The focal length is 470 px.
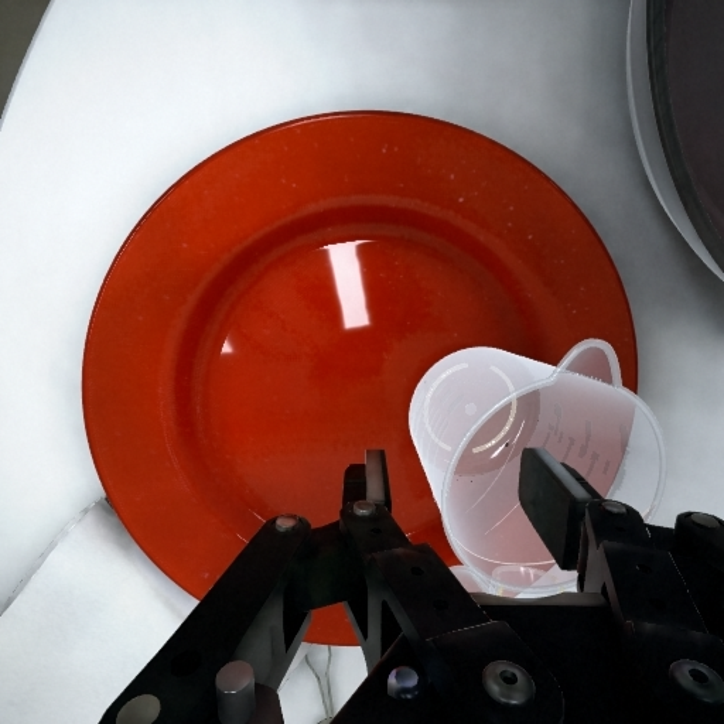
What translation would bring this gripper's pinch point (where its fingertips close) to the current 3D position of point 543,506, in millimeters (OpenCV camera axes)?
(23, 5, -24)

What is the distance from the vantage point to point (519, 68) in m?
0.223

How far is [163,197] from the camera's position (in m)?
0.192

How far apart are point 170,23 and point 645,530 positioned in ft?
0.853

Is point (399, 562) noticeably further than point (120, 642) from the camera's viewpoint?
No

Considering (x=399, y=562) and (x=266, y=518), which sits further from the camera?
(x=266, y=518)

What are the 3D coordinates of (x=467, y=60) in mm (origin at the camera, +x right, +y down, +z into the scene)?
(49, -141, 221)

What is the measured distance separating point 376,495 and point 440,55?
0.203m

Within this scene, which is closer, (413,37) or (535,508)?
(535,508)

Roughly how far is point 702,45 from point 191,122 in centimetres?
24.1

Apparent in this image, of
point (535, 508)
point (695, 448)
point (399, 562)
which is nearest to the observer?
point (399, 562)

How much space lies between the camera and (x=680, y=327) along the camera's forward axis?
259 mm

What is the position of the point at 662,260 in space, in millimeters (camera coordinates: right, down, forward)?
(159, -53, 250)

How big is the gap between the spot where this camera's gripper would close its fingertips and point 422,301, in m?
0.095

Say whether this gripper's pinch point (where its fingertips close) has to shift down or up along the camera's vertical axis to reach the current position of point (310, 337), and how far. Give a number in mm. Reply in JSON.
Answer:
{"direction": "up", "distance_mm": 50}

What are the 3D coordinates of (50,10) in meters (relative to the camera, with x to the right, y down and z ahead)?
(-0.134, -0.152, 0.204)

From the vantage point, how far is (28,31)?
32.40 inches

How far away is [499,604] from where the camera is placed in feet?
0.288

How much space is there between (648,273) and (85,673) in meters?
0.368

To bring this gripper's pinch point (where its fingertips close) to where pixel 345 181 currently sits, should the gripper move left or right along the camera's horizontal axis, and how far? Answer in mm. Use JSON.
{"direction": "left", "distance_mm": 38}

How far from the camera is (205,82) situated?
0.703 ft

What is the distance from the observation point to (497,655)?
0.217ft

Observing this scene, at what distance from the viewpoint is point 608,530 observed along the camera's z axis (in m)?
0.108

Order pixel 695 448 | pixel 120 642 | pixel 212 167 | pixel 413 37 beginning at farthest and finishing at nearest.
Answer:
pixel 695 448 > pixel 120 642 > pixel 413 37 > pixel 212 167

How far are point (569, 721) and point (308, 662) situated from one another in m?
0.261

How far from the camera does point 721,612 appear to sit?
0.110 m

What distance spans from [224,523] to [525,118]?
0.815ft
